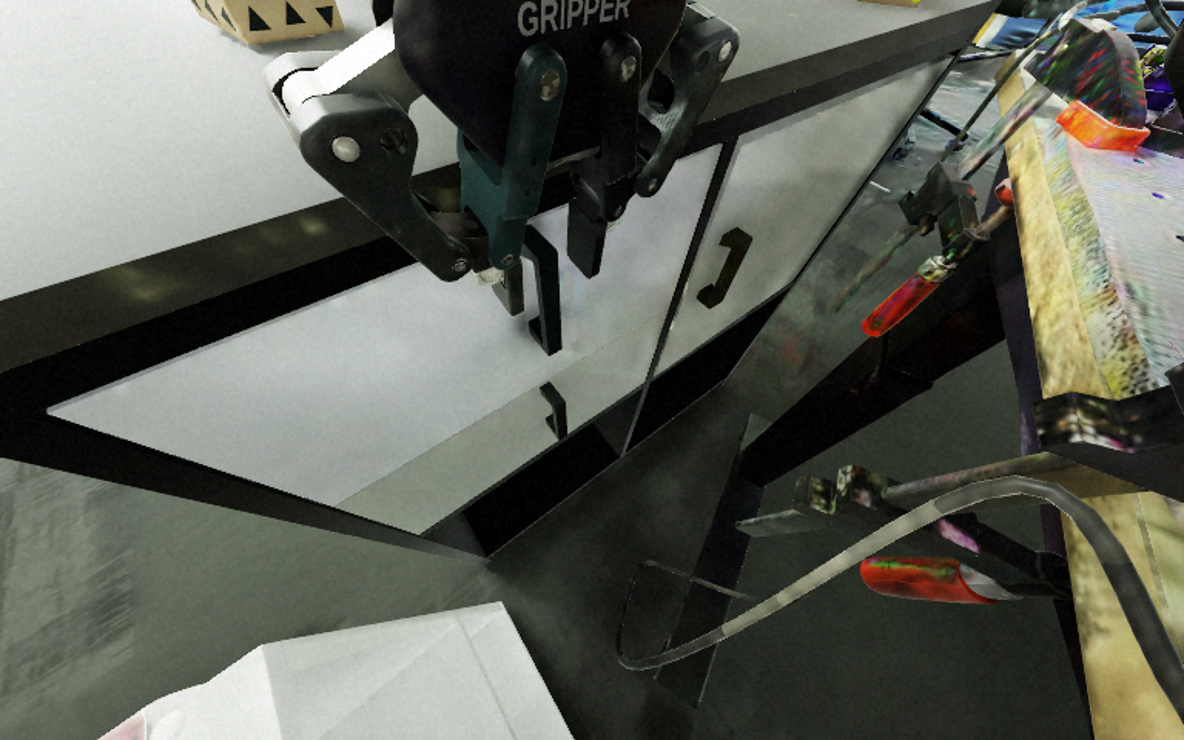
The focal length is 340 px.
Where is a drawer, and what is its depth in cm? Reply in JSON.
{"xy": [489, 447], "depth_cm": 34.3}
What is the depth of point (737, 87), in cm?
20.4
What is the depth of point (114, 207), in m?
0.116
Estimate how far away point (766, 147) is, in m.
0.263
